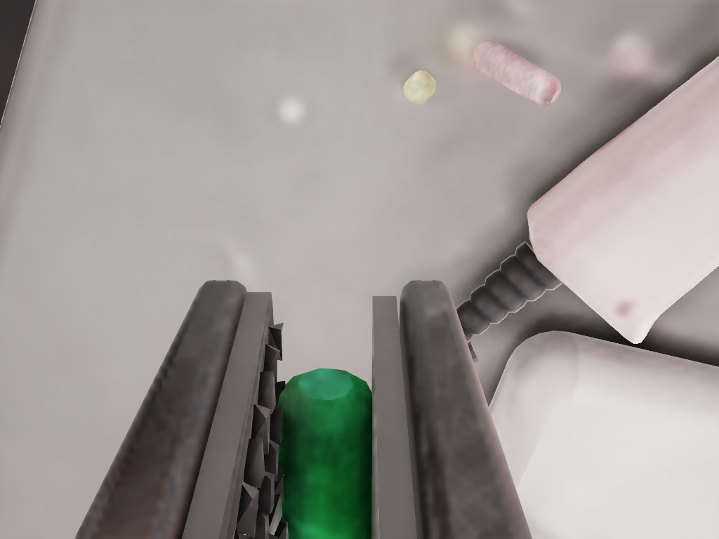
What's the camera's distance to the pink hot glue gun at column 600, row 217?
Roughly 13.7 cm from the viewpoint.
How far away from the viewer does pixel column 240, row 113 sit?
Estimated at 15.0 cm.
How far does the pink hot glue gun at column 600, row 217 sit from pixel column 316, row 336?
6.4 cm or so.
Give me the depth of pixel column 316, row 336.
The camera is 17.2 cm from pixel column 316, row 336.
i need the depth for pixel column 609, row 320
That's 14.9 cm.
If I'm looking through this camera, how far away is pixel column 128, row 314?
16.9 cm, roughly.
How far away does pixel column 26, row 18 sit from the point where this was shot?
I'd estimate 15.5 cm.
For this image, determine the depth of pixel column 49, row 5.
14.2 cm from the camera.
